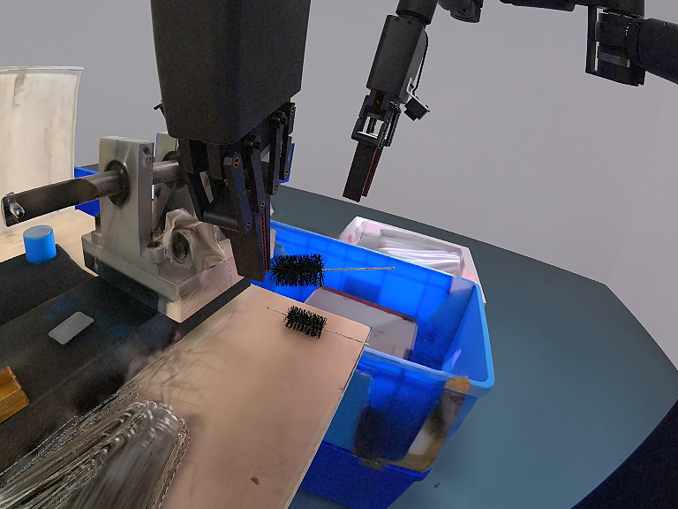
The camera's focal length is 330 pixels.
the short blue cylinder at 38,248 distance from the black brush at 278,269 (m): 0.361
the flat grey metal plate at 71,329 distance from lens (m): 0.192
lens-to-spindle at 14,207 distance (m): 0.127
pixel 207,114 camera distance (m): 0.118
